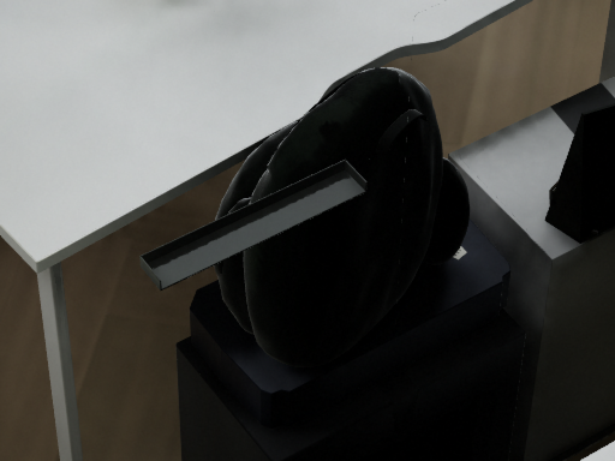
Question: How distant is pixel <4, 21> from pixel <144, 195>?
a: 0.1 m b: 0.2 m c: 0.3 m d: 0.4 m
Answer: d: 0.4 m

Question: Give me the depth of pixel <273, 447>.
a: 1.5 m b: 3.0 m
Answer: b: 3.0 m

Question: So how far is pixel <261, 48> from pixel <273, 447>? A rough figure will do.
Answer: 0.6 m

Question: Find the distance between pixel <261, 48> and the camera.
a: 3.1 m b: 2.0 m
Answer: a: 3.1 m

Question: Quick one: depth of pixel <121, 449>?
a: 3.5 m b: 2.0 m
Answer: a: 3.5 m

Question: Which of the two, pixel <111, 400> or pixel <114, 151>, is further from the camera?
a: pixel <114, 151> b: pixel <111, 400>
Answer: b: pixel <111, 400>

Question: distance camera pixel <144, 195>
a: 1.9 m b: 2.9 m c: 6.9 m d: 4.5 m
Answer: b: 2.9 m

